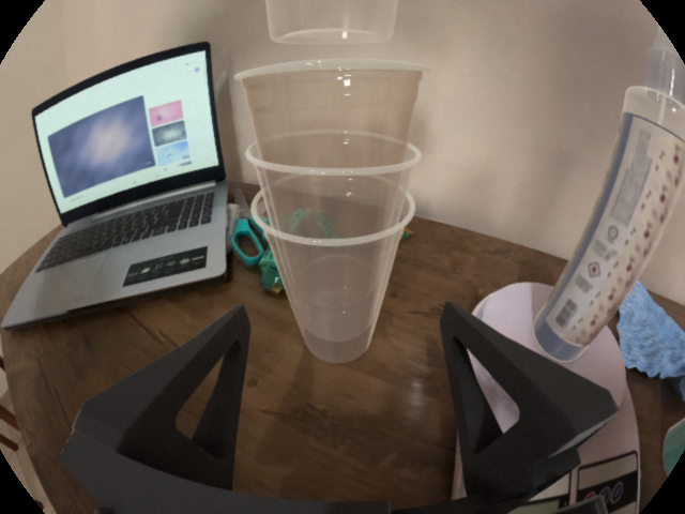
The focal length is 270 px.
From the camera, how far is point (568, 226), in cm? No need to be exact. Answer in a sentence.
Point (568, 226) appears at a camera distance of 27 cm.
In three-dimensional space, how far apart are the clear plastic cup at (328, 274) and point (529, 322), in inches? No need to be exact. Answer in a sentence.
The vector from the clear plastic cup at (328, 274) to point (529, 322) has a length of 6 in.
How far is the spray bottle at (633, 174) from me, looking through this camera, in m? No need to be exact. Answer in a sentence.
The spray bottle at (633, 174) sits 0.07 m from the camera.
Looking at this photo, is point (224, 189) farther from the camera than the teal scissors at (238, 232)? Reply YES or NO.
YES
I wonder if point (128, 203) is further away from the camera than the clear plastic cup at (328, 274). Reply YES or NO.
YES
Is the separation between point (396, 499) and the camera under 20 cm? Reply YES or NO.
YES
